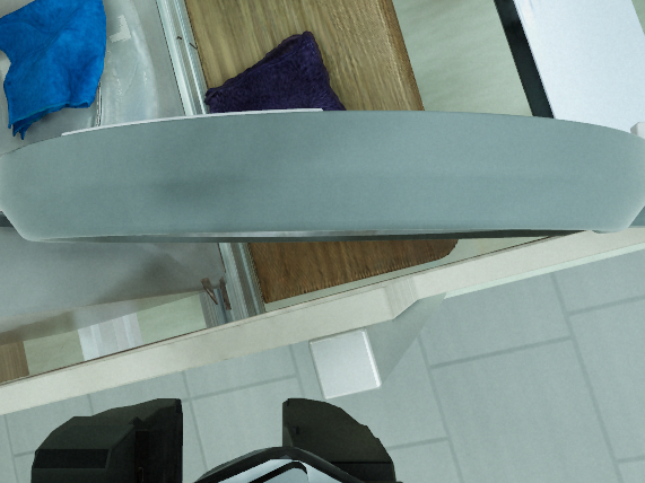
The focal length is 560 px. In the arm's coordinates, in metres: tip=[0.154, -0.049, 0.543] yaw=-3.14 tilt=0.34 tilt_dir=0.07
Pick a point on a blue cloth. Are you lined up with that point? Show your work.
Blue cloth: at (63, 68)
Where the gripper would land: (419, 297)
Error right in the picture ≈ -0.218 m
Error up in the picture ≈ 0.172 m
Picture right, in the arm's axes = (cos(yaw), sin(yaw)) = (cos(-3.14), sin(-3.14)) = (-1.000, -0.002)
Picture up, in the arm's axes = (-sin(yaw), cos(yaw)) = (0.002, -1.000)
Move = error right × picture right + error up × picture up = -0.218 × (-1.000, -0.002) + 0.172 × (0.002, -1.000) = (0.218, -0.172) m
Target = tip + move = (0.154, -0.049) + (0.218, -0.172) = (0.372, -0.221) m
Distance to move = √(0.218² + (-0.172)²) = 0.278 m
Lined up (within 0.02 m)? 0.278 ≥ 0.02, so no
